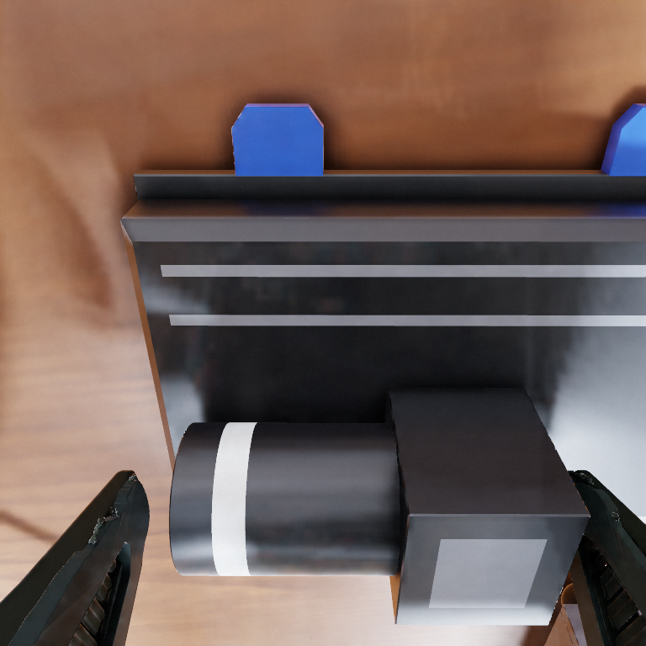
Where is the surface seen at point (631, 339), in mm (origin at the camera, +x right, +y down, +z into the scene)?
(63, 3, 109)

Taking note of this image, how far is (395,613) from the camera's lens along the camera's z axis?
0.10 m

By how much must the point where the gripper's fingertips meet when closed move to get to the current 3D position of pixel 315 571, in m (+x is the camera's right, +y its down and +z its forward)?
(-0.009, 0.011, -0.014)

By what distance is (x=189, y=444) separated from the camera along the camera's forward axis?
0.10m

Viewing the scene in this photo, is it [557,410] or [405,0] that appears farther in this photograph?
[557,410]

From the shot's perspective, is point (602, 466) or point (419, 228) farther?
point (602, 466)

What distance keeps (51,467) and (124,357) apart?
0.173ft

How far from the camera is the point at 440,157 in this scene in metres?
0.11

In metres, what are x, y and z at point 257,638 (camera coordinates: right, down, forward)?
(-0.027, 0.130, 0.219)

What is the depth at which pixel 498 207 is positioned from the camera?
106mm

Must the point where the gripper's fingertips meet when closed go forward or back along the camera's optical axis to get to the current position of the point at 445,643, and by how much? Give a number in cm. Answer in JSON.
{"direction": "forward", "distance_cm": 10.7}

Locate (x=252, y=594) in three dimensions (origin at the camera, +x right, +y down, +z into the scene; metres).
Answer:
(-0.027, 0.103, 0.201)

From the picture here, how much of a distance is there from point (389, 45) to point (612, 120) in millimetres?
48

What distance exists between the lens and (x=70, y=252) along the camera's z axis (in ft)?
0.40

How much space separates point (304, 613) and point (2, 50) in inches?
8.09

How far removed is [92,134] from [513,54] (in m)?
0.08

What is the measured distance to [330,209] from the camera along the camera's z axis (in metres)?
0.10

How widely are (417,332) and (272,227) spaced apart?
0.04 m

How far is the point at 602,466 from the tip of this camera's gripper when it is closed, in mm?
61

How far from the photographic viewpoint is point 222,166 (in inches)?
4.40

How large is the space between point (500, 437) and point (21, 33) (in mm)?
118

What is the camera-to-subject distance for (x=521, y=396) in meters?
0.11

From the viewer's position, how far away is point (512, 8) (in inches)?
3.77

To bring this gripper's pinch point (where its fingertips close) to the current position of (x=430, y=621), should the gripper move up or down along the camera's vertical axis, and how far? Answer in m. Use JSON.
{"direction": "down", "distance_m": 0.022}

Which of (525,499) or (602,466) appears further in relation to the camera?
(602,466)
